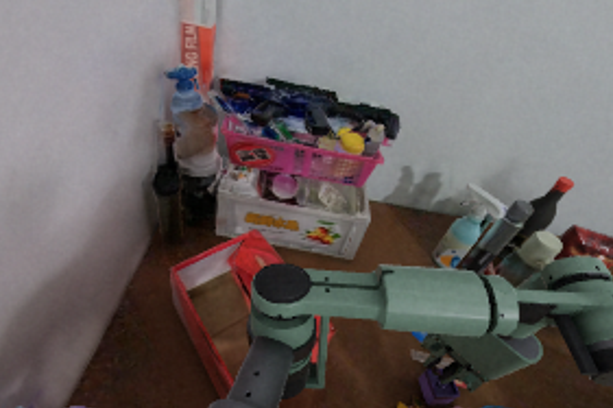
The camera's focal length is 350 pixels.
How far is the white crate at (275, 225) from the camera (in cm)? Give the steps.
Physical size ≈ 35.3 cm
Edge pixels: (216, 215), (370, 222)
Size in the image = √((370 − 216)² + (222 − 215)²) = 154 px
Depth = focal length × physical size ÷ size in the image = 350 × 35.3 ÷ 154 = 80.2 cm
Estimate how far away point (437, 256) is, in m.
0.859
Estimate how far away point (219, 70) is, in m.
0.855
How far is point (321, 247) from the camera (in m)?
0.852
